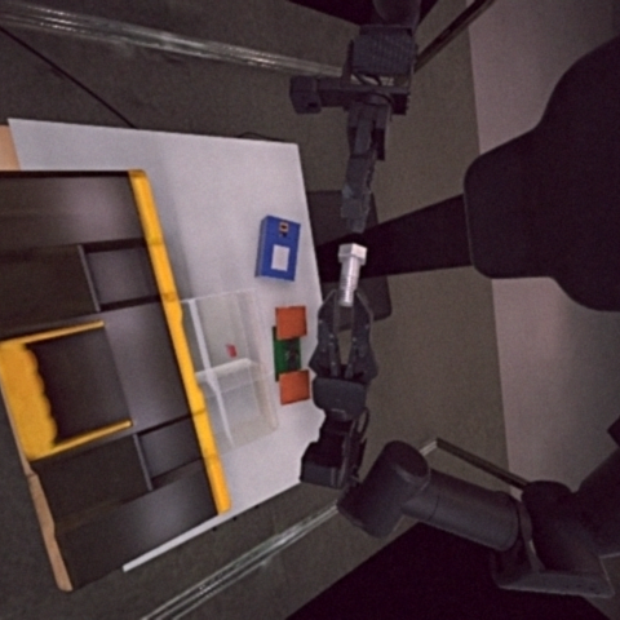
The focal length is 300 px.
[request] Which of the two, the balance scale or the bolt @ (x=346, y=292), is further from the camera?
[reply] It would be the balance scale.
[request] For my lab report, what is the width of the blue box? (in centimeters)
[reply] About 8.6 centimeters.
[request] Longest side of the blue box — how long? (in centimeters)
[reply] 13.5 centimeters.
